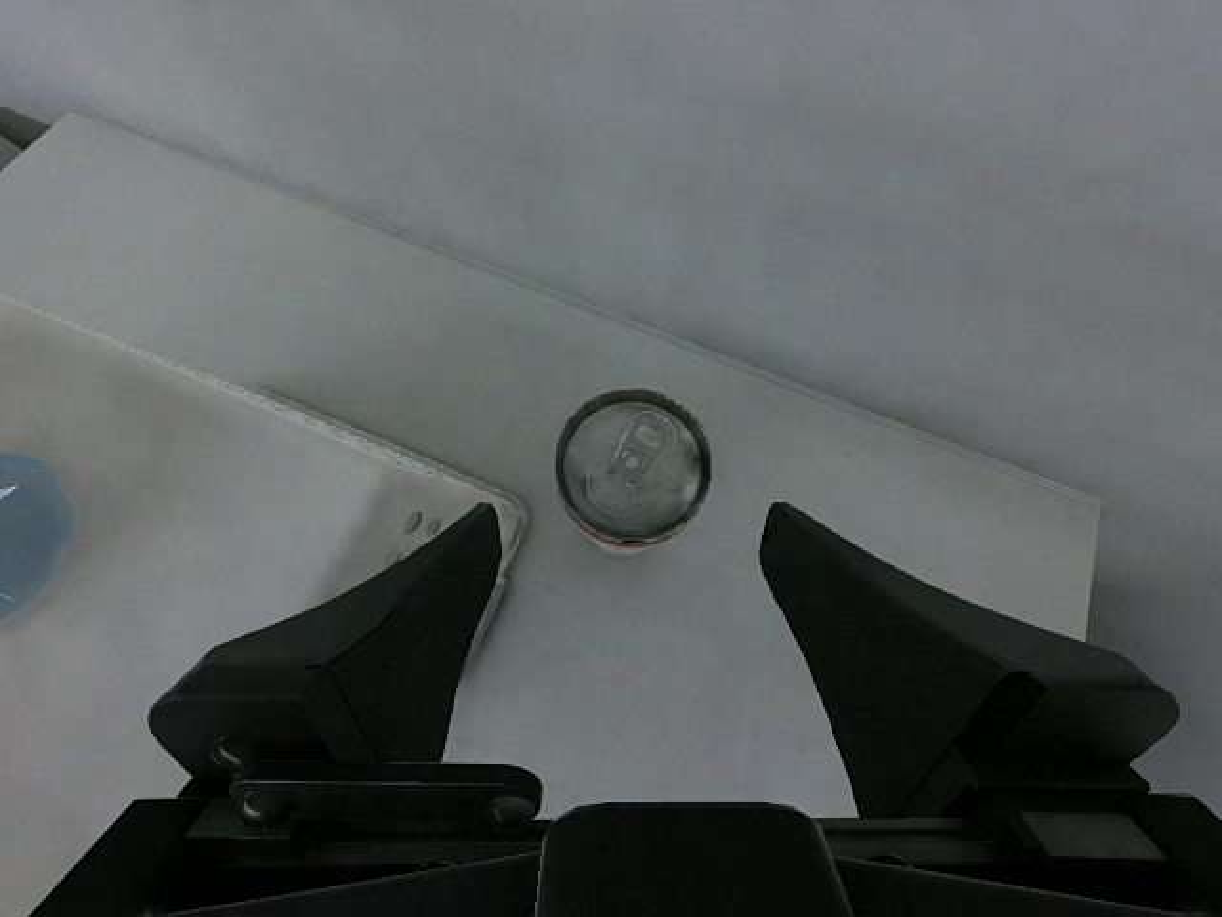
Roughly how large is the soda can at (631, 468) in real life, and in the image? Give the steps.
Actual size ≈ 5.7 cm
Edge pixels: (575, 525), (689, 410)
Apparent size = √((689 - 575)² + (525 - 410)²) = 162 px
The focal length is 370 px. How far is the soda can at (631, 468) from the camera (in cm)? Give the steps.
Distance = focal length · actual size / apparent size = 370 · 5.7 / 162 = 13.0 cm
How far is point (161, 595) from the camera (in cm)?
12.1
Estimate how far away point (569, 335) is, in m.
0.310
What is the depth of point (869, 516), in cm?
26.7
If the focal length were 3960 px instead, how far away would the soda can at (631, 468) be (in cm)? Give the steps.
Distance = focal length · actual size / apparent size = 3960 · 5.7 / 162 = 139.3 cm
